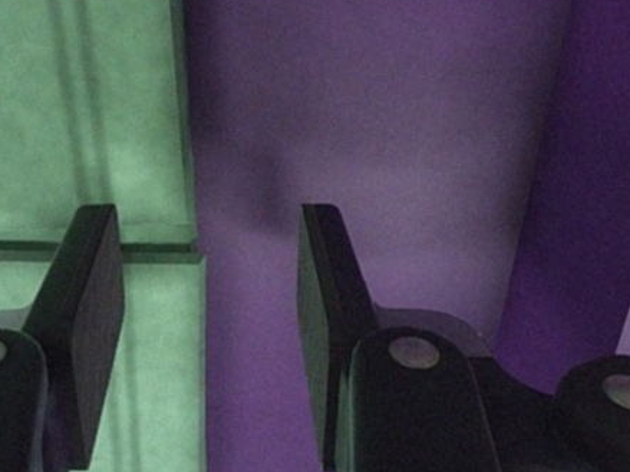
Roughly how far is pixel 576,378 from pixel 560,276 in the actual scene in cm? No need to be exact. Reply in plain English.
=> The vector from pixel 576,378 to pixel 560,276 has a length of 6 cm.
distance from camera to pixel 576,378 in cm? No need to be exact. Reply in plain English.
=> Seen from the camera, pixel 576,378 lies at a depth of 7 cm.
What's the z-distance of pixel 55,101 from the camera in cm? No need to be exact. Reply in plain English.
=> From the viewpoint of this photo, pixel 55,101 is 10 cm away.
Report the depth value at pixel 444,134. In cm, please. No need to be exact. Reply in plain English.
=> The scene depth at pixel 444,134 is 12 cm.
Determine whether pixel 626,178 is positioned at a distance of less than 17 cm from the camera. Yes or no?
=> Yes.
What is the distance between the camera and pixel 488,83 in cm? No need to be exact. Reply in plain English.
=> Pixel 488,83 is at a depth of 12 cm.
I want to know how far pixel 447,98 is from the camera. In cm, please. No need to be exact. Reply in plain English.
=> The image puts pixel 447,98 at a depth of 12 cm.
Could you estimate how far pixel 560,276 is from the camera in cm? No need to be exact. Reply in plain English.
=> Relative to the camera, pixel 560,276 sits at a depth of 12 cm.
